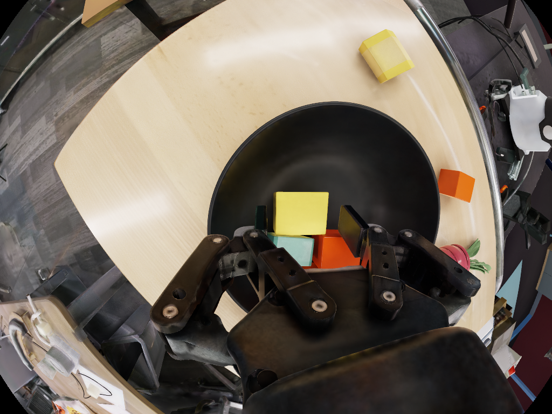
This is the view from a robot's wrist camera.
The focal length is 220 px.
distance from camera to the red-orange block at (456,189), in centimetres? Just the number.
17.3
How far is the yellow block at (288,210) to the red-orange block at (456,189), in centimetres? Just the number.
17.5
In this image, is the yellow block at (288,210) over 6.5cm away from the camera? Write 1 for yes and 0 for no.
1
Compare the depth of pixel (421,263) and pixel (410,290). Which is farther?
pixel (421,263)
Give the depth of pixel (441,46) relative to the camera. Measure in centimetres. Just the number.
18.4
